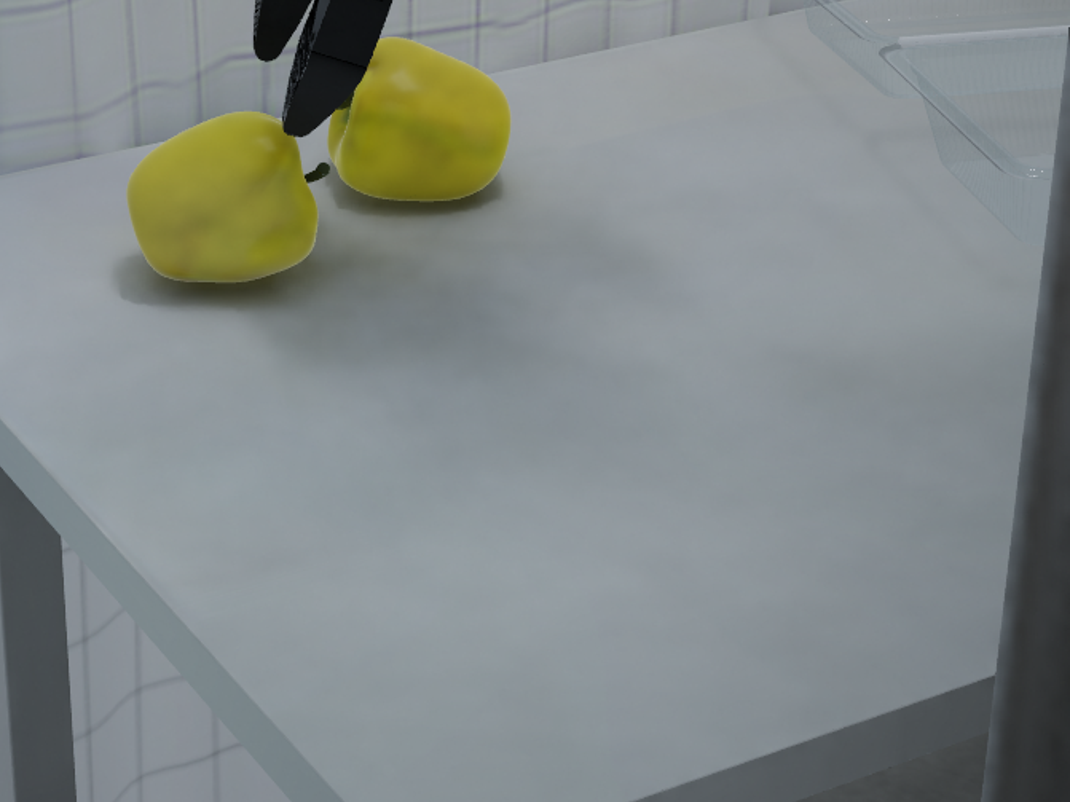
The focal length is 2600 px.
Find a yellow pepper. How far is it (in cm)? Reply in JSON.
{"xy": [203, 212], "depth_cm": 119.1}
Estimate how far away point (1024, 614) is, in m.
0.410
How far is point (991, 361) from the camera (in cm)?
114.0
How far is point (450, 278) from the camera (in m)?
1.229
